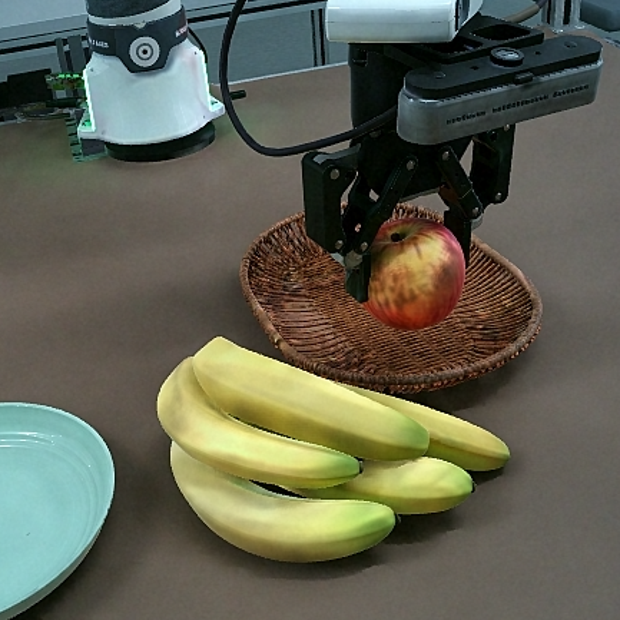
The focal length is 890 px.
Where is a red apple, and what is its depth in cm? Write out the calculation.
Pixel: (410, 292)
Edge pixels: (408, 330), (423, 217)
Size in pixels = sqrt((423 - 408)**2 + (330 - 217)**2) = 114 px
Physical size ~ 7.4 cm
Distance from the camera = focal length * physical size / size in pixels = 890 * 7.4 / 114 = 57.8 cm
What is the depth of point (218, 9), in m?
1.860
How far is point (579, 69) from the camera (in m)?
0.458
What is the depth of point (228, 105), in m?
0.610
